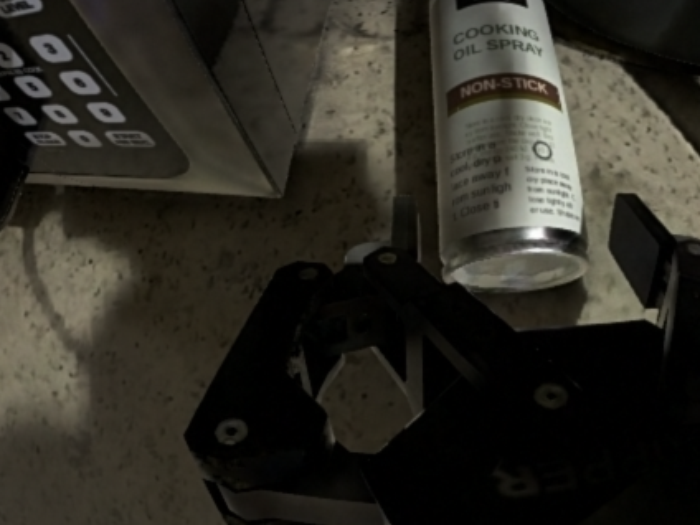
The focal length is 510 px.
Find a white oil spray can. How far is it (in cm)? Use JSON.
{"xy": [534, 223], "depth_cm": 15.2}
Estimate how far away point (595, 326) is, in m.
0.099
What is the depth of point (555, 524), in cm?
6.1
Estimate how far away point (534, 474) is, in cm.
6.9
